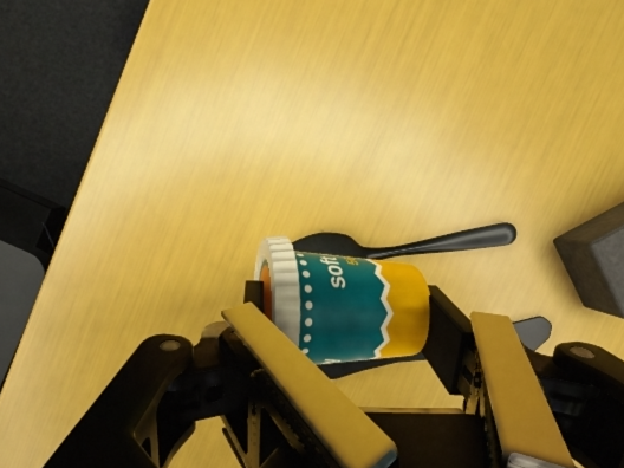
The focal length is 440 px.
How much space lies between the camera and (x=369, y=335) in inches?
5.90

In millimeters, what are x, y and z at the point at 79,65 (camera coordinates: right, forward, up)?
(-642, 1166, 464)

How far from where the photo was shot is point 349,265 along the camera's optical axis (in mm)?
157

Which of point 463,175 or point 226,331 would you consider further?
point 463,175

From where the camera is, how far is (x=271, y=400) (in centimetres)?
8.8

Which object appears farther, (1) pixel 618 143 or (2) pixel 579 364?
(1) pixel 618 143

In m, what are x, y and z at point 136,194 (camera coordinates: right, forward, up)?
(-0.105, 0.254, 0.024)

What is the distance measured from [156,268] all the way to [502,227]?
21.2 centimetres

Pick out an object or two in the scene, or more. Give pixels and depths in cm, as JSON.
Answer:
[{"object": "black plastic spoon", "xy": [340, 241], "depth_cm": 26.6}]

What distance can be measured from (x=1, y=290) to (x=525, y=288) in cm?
39.5

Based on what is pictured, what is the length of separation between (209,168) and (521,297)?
0.21 metres

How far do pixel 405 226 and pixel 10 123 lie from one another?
1.28 m

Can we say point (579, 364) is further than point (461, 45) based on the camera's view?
No

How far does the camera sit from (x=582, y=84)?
0.29m

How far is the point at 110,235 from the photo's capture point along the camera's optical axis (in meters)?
0.25

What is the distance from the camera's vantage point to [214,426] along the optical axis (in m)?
0.27

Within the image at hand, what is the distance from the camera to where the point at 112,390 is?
90 mm

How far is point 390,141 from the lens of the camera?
27.4 centimetres
